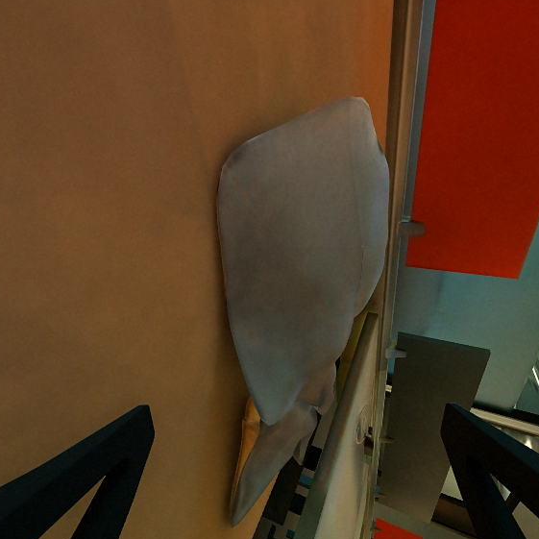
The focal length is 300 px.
Q1. which way in the cam pic up or down so the jaws face the crumpled cloth at 281,250
A1. up

Q2. Is the surface at 58,125 at a distance of less than 66 mm from the tips of the gripper fingers?
A2. no

Q3. tcp to the surface at 303,439 along the approach axis, how far
A3. 151 mm

Q4. Based on the wrist camera image, which vertical direction must the end effector shift to point directly at the surface at 3,70?
A4. up

Q5. Could you work out how far sideways the hand must move to line up with the crumpled cloth at 281,250?
A5. left: 11 mm

